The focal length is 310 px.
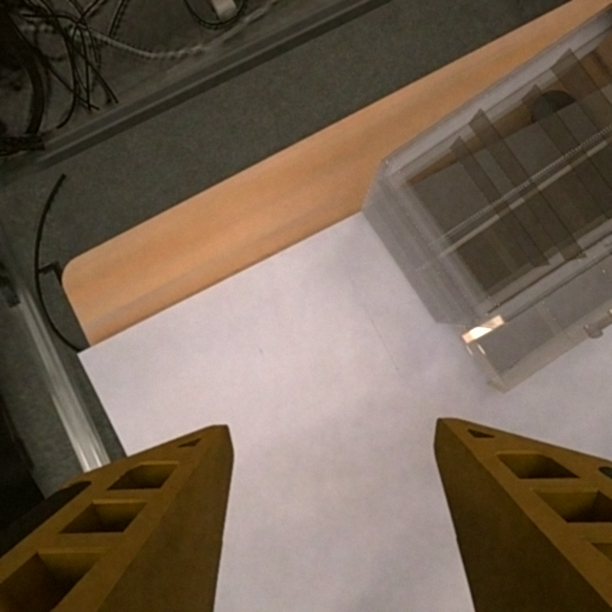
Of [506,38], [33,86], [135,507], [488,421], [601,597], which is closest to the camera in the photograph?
[601,597]

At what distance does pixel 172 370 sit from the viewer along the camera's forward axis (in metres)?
0.307

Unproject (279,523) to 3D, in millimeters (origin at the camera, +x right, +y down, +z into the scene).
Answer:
(-26, 212, 300)

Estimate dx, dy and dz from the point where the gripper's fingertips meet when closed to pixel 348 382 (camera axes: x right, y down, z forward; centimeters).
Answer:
(3.4, 3.7, 20.9)

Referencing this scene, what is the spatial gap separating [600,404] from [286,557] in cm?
33.2

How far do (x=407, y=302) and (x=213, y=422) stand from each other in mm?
224

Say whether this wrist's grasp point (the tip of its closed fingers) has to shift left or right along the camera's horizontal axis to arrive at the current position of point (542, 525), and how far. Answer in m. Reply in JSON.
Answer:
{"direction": "right", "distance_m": 0.027}

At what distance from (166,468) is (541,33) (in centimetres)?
48.1

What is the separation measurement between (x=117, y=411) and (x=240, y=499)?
0.151 m

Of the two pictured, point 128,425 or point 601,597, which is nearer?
point 601,597

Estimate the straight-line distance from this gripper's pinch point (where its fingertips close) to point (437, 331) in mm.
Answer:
238

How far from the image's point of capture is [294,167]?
324 millimetres

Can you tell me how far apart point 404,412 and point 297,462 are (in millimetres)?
115

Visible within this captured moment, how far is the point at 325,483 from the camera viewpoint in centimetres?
29.9

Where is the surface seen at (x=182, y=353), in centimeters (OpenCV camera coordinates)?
(-12.4, 4.7, 30.7)

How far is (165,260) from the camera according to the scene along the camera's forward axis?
330mm

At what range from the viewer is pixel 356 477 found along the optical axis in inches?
11.72

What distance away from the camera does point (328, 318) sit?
0.989ft

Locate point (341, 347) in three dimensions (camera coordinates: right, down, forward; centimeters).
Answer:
(3.5, 4.1, 30.0)

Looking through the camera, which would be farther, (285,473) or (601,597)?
(285,473)

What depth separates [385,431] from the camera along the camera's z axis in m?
0.297

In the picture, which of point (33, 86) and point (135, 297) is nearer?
point (135, 297)

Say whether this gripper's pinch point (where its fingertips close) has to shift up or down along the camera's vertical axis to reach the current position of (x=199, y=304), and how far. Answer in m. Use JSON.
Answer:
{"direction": "up", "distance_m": 0.038}

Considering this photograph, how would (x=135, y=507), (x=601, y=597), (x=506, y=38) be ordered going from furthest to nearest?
(x=506, y=38) > (x=135, y=507) > (x=601, y=597)

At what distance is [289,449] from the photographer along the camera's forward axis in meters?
0.301

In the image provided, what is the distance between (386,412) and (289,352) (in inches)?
4.36

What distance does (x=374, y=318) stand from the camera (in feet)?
0.982
